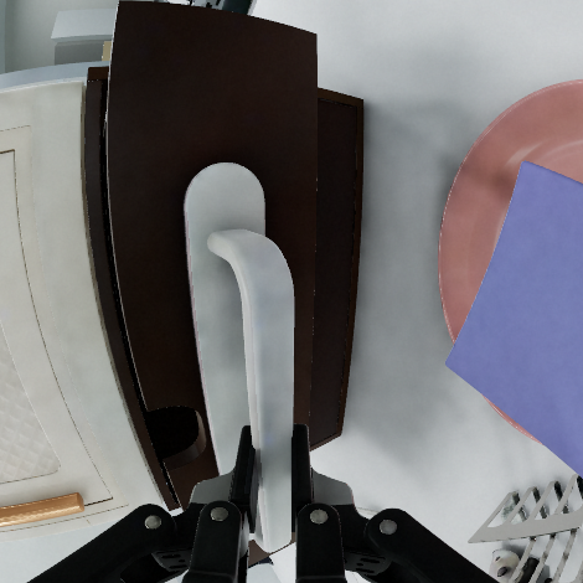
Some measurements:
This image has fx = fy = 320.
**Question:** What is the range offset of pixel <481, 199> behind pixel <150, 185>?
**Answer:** 7.4 cm, approximately.

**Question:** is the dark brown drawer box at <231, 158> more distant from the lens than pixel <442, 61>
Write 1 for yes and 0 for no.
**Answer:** 0

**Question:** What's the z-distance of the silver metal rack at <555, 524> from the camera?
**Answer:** Around 9.6 cm.

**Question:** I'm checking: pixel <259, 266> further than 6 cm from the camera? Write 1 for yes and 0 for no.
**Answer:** 1

